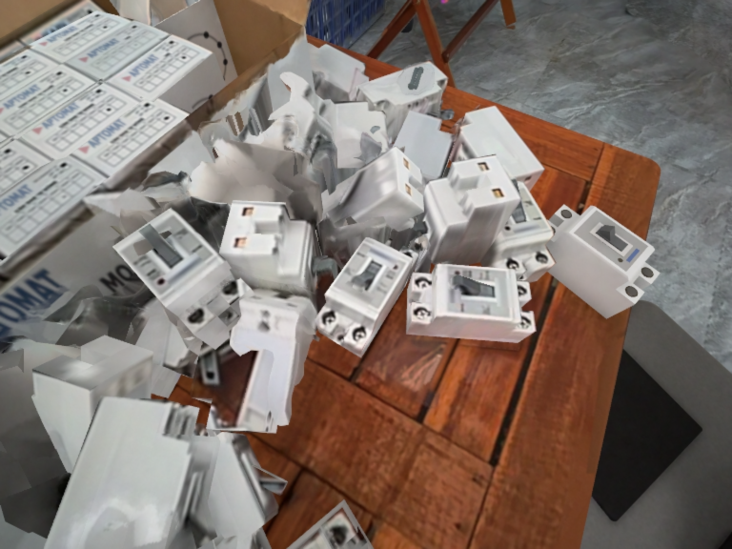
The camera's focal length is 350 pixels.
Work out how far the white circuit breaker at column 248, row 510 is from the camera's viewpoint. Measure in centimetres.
15.2
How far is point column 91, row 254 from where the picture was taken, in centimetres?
18.2
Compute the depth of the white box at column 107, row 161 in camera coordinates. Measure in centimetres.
17.9
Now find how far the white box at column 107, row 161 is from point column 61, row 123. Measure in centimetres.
4.3
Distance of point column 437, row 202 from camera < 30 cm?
Yes.
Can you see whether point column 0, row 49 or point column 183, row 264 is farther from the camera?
point column 0, row 49
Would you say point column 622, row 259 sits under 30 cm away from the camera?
Yes.
